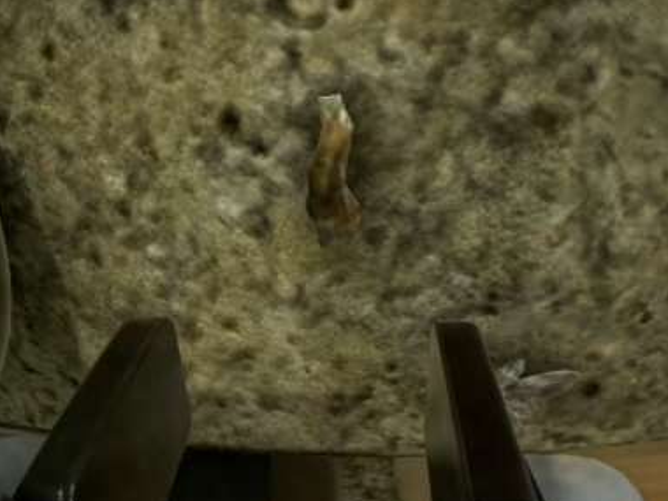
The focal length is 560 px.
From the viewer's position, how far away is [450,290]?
0.554ft

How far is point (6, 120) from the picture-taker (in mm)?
160

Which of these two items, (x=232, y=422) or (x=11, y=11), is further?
(x=232, y=422)

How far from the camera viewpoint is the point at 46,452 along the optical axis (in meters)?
0.050

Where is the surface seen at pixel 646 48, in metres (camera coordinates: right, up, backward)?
(0.076, 0.050, -0.116)

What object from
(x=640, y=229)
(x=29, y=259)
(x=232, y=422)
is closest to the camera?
(x=640, y=229)

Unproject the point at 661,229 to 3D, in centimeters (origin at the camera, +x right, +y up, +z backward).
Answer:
(9.5, 0.6, -14.3)

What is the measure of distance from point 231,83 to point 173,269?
71 millimetres

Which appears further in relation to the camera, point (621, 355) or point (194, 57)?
point (621, 355)

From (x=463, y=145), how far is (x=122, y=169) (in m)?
0.102

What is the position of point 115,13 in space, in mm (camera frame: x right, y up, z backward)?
(-60, 64, -135)

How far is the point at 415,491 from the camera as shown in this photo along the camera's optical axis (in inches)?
16.11

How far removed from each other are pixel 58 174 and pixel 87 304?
0.187ft

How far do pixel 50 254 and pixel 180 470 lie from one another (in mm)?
156

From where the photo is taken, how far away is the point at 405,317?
178mm

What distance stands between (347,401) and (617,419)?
0.106 m

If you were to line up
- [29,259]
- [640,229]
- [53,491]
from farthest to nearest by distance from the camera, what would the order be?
[29,259], [640,229], [53,491]

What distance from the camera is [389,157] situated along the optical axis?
14.7cm

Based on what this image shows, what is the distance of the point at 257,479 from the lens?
0.906ft

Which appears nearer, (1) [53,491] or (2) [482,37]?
(1) [53,491]

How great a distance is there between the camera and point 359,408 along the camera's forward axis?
0.208m

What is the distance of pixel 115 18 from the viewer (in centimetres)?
13.6

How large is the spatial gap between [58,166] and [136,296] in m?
0.055
